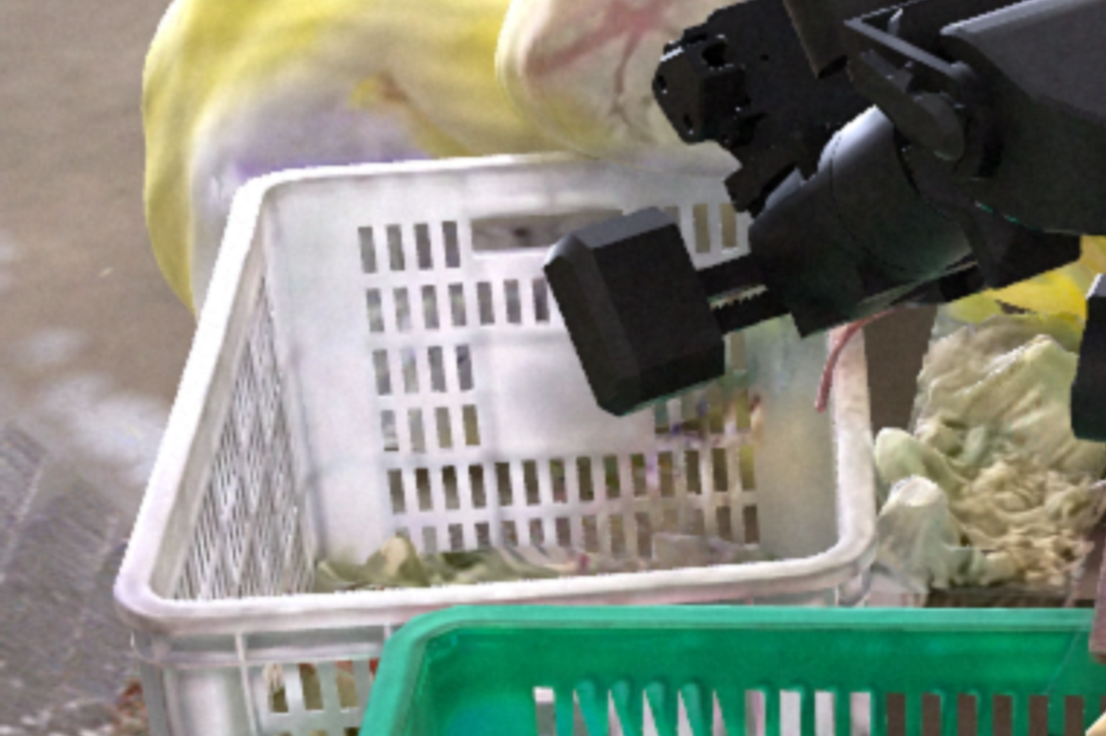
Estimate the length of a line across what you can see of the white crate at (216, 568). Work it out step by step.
Real size ≈ 35.1 cm
Edge pixels: (117, 612), (872, 562)
Size in pixels = sqrt((872 - 117)^2 + (612 - 562)^2) = 757 px
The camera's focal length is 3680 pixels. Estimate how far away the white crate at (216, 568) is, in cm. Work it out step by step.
Distance from the camera = focal length * real size / size in pixels = 3680 * 35.1 / 757 = 170.6 cm
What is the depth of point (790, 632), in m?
1.669
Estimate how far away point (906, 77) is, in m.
1.105
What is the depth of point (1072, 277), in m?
1.830
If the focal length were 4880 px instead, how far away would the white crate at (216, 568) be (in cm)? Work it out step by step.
Distance from the camera = focal length * real size / size in pixels = 4880 * 35.1 / 757 = 226.3 cm
